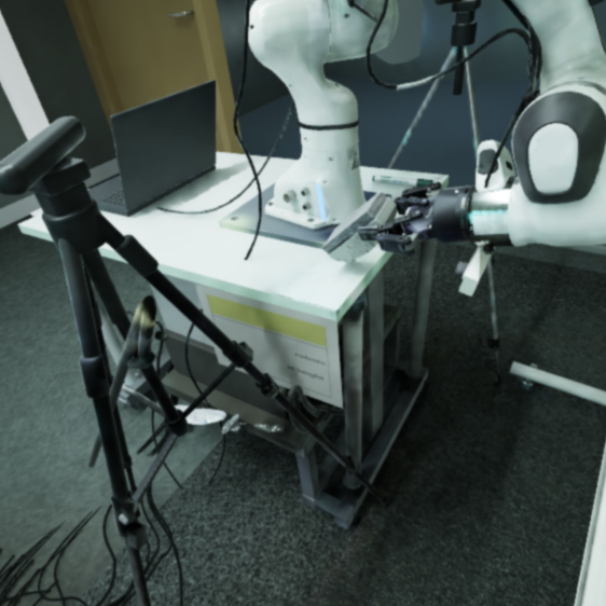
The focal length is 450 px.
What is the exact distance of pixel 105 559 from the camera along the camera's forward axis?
1.142 m

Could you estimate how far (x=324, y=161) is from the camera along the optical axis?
857 millimetres

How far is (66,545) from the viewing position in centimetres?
117.4

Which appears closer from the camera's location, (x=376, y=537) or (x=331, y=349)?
(x=331, y=349)

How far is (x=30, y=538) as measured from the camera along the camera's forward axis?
1.207 metres

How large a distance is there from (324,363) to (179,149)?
27.33 inches

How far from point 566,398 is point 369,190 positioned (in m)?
0.933

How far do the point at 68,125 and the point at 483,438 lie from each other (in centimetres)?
128.4

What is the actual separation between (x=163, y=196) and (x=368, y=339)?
0.636 meters

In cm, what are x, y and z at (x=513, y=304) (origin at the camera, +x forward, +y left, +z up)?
(179.1, -83.5, -0.8)

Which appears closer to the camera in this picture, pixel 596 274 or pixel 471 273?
pixel 471 273

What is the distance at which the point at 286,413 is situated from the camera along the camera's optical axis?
1.077 m

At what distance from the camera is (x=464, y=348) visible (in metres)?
1.623

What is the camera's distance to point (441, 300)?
1860 mm

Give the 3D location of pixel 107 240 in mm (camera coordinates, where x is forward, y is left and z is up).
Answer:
(556, 243, 77)

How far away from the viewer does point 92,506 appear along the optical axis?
1.267m

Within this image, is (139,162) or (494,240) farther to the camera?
(139,162)

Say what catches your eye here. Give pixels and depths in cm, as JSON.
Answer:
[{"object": "grey eraser", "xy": [373, 215], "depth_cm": 66.6}, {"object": "laptop", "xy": [165, 164], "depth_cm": 111.4}]
